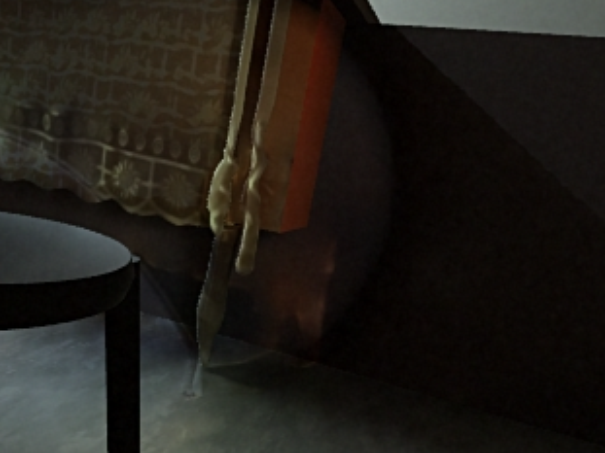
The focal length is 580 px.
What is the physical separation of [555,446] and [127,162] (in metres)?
1.244

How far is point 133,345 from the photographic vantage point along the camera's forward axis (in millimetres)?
499

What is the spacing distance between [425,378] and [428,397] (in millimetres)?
50

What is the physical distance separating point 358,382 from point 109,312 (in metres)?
1.150

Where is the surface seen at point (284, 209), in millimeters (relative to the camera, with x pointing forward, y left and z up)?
(1372, 52, 37)

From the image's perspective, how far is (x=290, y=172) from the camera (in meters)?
1.359

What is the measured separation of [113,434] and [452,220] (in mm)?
1159

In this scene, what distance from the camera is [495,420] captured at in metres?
1.473

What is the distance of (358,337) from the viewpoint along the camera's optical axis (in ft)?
5.219

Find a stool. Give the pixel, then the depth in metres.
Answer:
(53, 269), 0.376 metres

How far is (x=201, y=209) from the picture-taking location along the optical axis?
4.766 ft

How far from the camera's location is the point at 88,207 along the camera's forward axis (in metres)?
1.788

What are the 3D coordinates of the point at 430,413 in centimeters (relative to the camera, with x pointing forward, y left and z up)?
(143.4, -29.8, -45.7)

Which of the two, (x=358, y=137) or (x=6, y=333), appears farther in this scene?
(x=358, y=137)

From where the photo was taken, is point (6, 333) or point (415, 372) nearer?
point (6, 333)

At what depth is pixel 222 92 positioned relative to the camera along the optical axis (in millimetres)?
1424

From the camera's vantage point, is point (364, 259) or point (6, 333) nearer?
point (6, 333)

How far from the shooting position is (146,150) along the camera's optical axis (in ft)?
4.874
